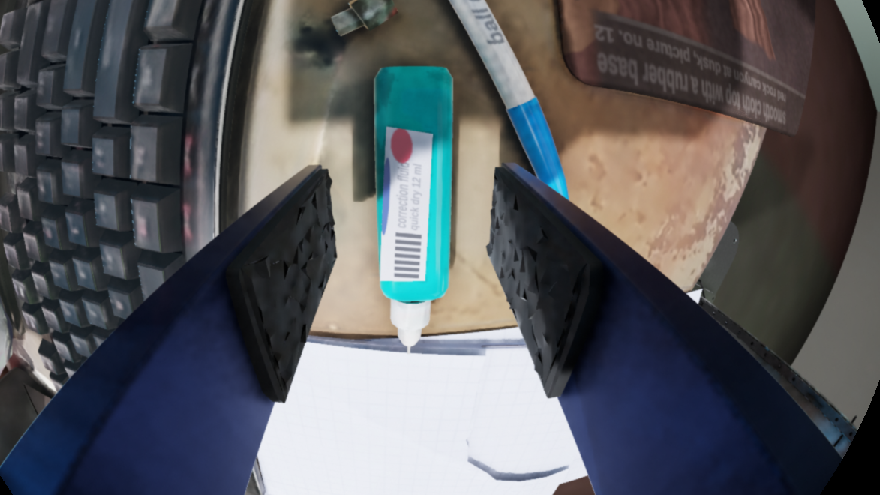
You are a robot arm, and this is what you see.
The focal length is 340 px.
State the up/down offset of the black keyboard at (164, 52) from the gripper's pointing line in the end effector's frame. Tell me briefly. 5.0cm up in the tool frame.
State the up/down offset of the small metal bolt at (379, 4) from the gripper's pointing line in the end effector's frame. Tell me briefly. 5.8cm up in the tool frame.
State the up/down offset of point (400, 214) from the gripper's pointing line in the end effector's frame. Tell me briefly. 0.5cm down in the tool frame.
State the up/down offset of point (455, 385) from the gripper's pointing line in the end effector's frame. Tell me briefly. 8.2cm down in the tool frame.
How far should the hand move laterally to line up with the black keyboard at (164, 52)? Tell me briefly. Should be 7.4cm left.
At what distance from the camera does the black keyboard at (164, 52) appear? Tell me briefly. Around 7.4cm.
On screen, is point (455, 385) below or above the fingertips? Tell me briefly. In the picture, point (455, 385) is below the fingertips.
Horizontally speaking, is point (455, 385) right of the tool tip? Yep
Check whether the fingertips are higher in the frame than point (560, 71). Nope.
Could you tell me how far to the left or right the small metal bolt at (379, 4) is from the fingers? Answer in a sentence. It's 0.9cm left.
